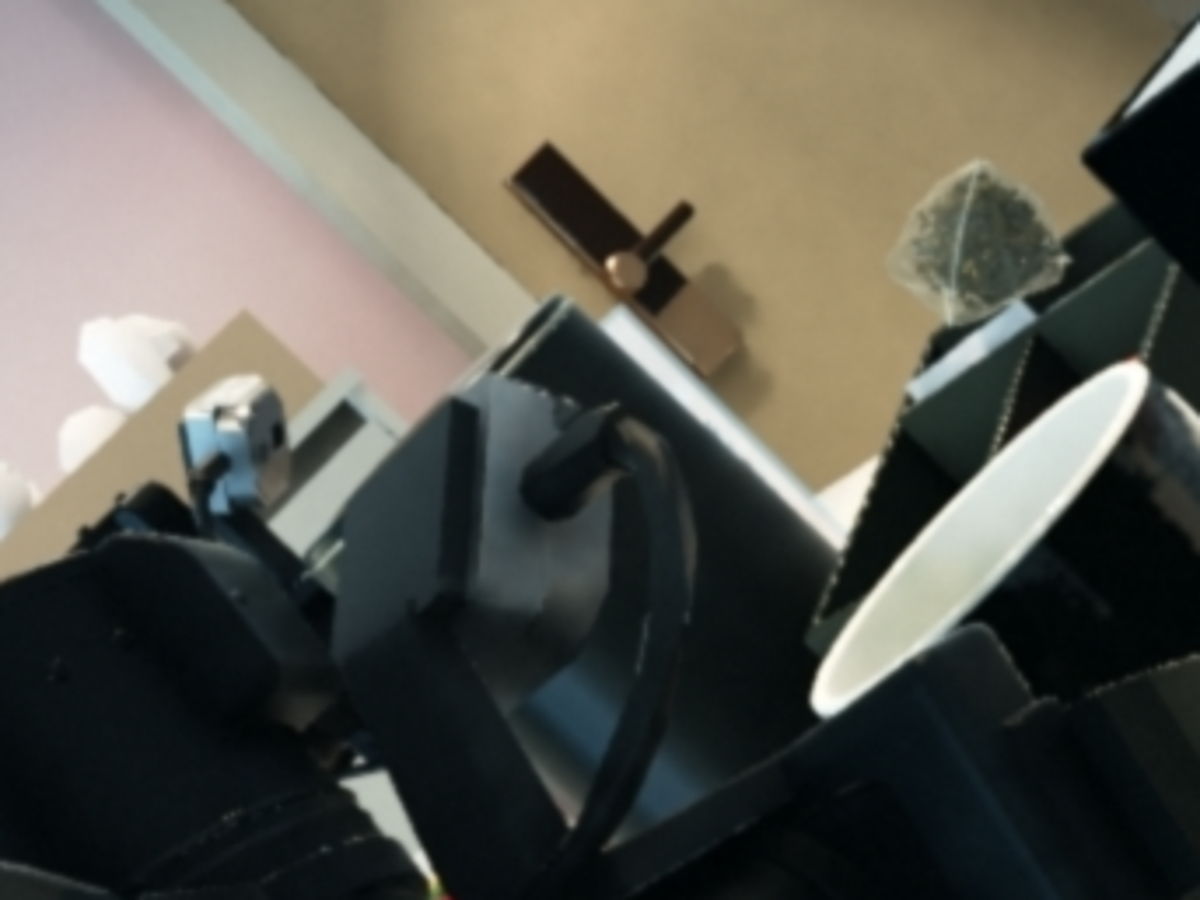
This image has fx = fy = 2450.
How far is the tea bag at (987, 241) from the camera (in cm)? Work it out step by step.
Actual size ~ 4.3 cm
Edge pixels: (925, 304), (1035, 194)
Size in pixels = sqrt((1035 - 925)**2 + (304 - 194)**2) = 156 px
Depth = focal length * actual size / size in pixels = 2450 * 4.3 / 156 = 67.5 cm
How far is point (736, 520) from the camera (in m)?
0.77
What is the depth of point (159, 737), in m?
0.31
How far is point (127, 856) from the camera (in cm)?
30.6
